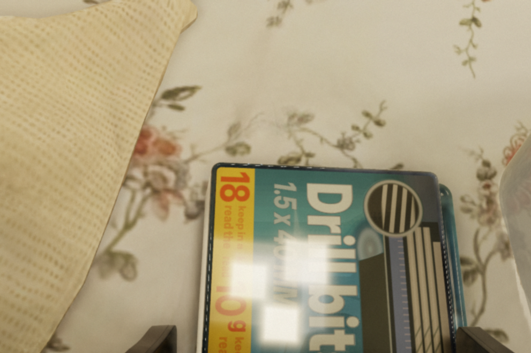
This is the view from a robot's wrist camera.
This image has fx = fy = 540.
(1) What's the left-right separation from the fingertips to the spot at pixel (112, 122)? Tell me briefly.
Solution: 7.6 cm to the left, more or less.
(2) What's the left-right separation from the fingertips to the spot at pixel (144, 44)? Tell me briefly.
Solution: 6.7 cm to the left, more or less.
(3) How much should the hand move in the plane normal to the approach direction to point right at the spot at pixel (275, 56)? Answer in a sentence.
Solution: Move the gripper 1.4 cm to the left and 10.9 cm up.
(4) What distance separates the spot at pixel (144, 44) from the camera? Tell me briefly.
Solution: It's roughly 21.9 cm from the lens.
